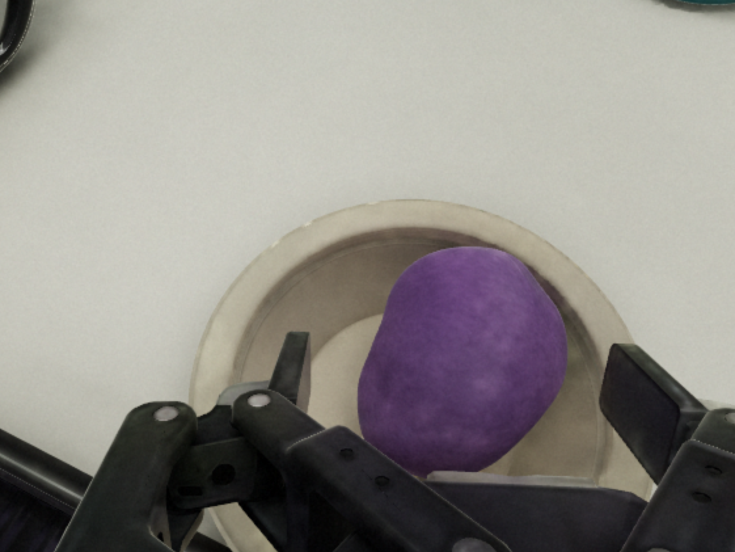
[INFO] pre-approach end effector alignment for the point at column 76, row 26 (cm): left 19.7; up 11.0
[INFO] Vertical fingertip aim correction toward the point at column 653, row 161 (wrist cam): up
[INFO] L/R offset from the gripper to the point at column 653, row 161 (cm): right 11.7
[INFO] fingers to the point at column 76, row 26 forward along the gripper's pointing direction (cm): 19.7
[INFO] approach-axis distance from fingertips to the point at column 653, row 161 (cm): 13.0
